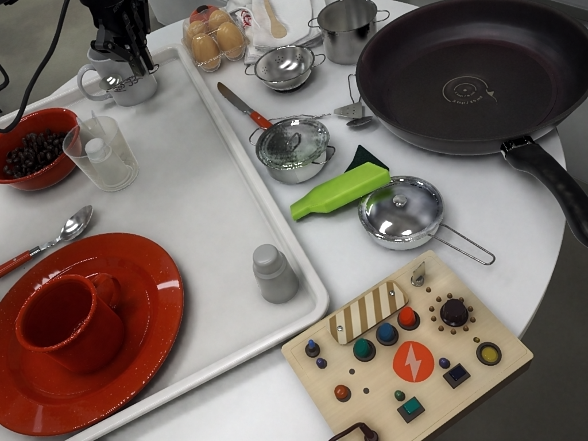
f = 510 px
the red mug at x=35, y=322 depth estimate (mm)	565
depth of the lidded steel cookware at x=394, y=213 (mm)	591
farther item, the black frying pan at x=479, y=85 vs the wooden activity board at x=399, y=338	black frying pan
